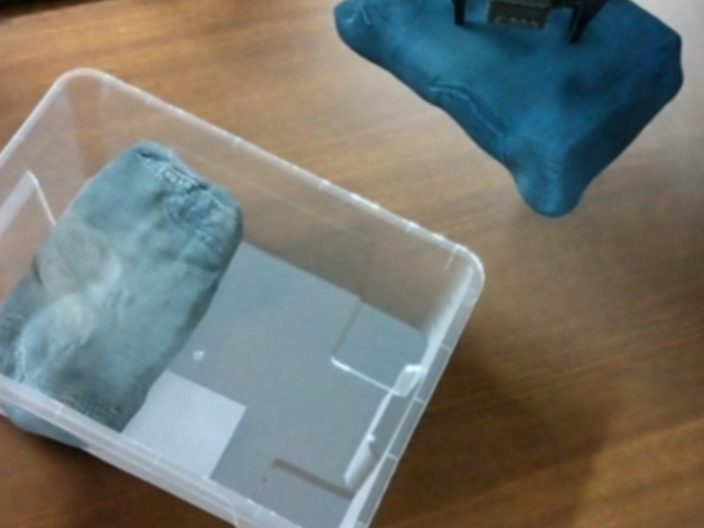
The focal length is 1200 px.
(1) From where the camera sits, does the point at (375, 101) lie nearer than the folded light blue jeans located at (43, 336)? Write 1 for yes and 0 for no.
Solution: 0
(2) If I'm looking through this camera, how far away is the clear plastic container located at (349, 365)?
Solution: The depth at the clear plastic container located at (349, 365) is 105.4cm.
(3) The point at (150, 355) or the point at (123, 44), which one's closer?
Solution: When the point at (123, 44) and the point at (150, 355) are compared by distance to the camera, the closer is the point at (150, 355).
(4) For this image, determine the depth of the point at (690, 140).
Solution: The distance from the camera to the point at (690, 140) is 121.1cm.
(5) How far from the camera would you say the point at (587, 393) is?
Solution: Along the camera's viewing axis, the point at (587, 393) is 106.9cm out.
